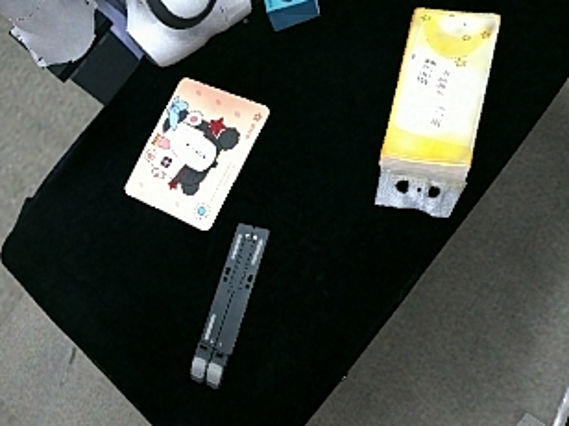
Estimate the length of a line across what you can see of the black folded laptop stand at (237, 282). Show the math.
Actual span ≈ 27.9 cm
Edges: (204, 381), (256, 226)
Apparent span = sqrt((256 - 204)^2 + (381 - 226)^2) = 163 px
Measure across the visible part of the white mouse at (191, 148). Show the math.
Actual span ≈ 9.7 cm
Edges: (170, 138), (214, 160)
Apparent span = sqrt((214 - 170)^2 + (160 - 138)^2) = 49 px
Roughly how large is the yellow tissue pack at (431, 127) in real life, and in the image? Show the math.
Actual span ≈ 31.8 cm
Edges: (415, 208), (456, 11)
Apparent span = sqrt((456 - 415)^2 + (208 - 11)^2) = 201 px
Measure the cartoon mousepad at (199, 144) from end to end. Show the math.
Actual span ≈ 25.8 cm
Edges: (166, 211), (226, 92)
Apparent span = sqrt((226 - 166)^2 + (211 - 92)^2) = 133 px
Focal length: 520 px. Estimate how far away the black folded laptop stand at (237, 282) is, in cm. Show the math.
Depth = focal length * actual span / apparent span = 520 * 27.9 / 163 = 89.0 cm
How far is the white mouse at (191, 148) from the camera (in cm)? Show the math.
Depth = focal length * actual span / apparent span = 520 * 9.7 / 49 = 102.9 cm
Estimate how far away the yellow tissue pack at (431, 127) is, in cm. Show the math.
Depth = focal length * actual span / apparent span = 520 * 31.8 / 201 = 82.3 cm
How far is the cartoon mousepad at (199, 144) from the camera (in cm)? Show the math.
Depth = focal length * actual span / apparent span = 520 * 25.8 / 133 = 100.9 cm
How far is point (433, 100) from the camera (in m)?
0.788
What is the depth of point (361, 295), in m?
0.834
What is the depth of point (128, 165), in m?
1.029
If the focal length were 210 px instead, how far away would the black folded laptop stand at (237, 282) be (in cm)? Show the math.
Depth = focal length * actual span / apparent span = 210 * 27.9 / 163 = 35.9 cm
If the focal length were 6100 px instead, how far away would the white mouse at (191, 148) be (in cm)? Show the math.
Depth = focal length * actual span / apparent span = 6100 * 9.7 / 49 = 1207.6 cm
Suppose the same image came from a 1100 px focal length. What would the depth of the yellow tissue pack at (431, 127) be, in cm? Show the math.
Depth = focal length * actual span / apparent span = 1100 * 31.8 / 201 = 174.0 cm
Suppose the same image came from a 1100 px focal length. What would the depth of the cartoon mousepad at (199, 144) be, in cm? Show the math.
Depth = focal length * actual span / apparent span = 1100 * 25.8 / 133 = 213.4 cm
